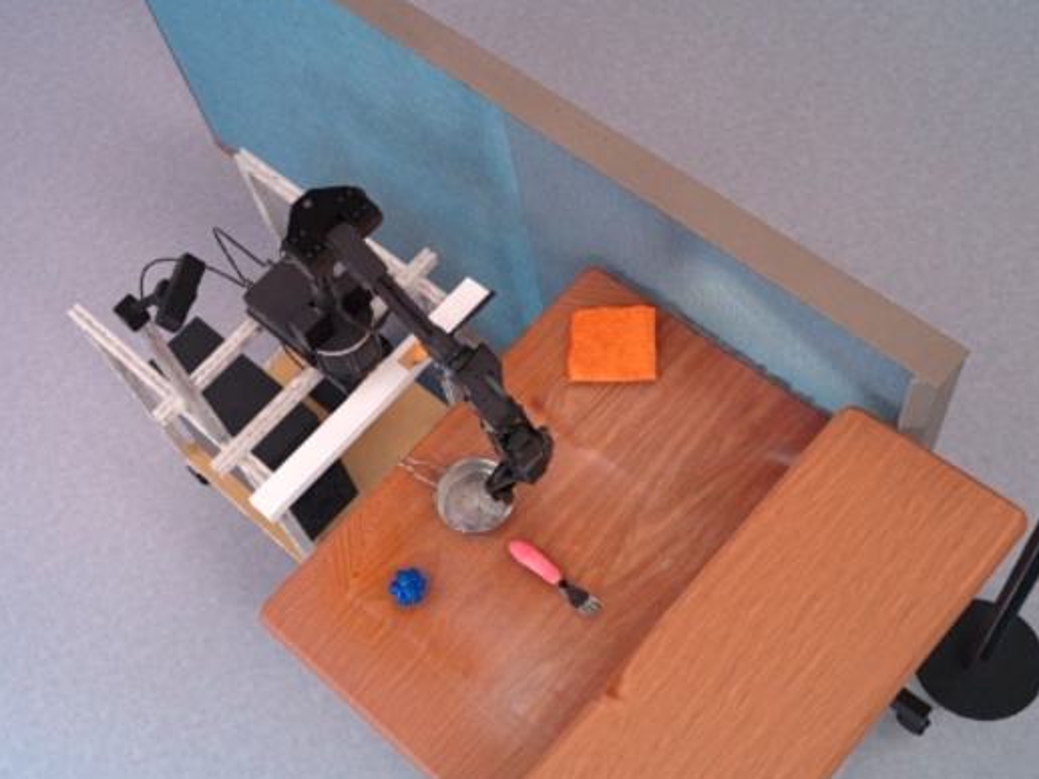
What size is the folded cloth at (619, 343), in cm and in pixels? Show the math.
Actual size ≈ 10.9 cm
Edge pixels: (568, 345), (654, 342)
Apparent size = √((654 - 568)² + (345 - 342)²) = 86 px
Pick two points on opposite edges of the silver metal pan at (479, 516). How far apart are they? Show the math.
Actual size ≈ 7.9 cm
Edge pixels: (454, 527), (455, 463)
Apparent size = √((455 - 454)² + (527 - 463)²) = 64 px
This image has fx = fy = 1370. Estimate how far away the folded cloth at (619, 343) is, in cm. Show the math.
Depth = focal length × actual size / apparent size = 1370 × 10.9 / 86 = 173.6 cm
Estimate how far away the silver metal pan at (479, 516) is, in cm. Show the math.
Depth = focal length × actual size / apparent size = 1370 × 7.9 / 64 = 169.1 cm
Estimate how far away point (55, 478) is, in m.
2.59
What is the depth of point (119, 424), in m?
2.62
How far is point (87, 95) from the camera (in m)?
3.05
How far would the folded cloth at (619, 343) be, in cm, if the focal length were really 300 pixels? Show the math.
Depth = focal length × actual size / apparent size = 300 × 10.9 / 86 = 38.0 cm
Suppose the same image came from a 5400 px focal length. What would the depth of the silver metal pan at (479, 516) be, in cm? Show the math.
Depth = focal length × actual size / apparent size = 5400 × 7.9 / 64 = 666.6 cm
